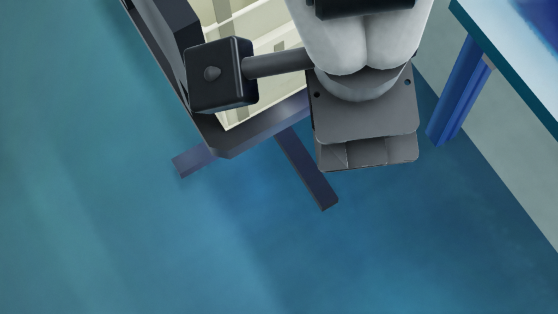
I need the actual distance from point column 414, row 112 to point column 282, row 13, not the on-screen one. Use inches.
16.3
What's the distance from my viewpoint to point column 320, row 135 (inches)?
16.4
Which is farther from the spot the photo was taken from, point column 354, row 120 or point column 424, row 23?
point column 354, row 120
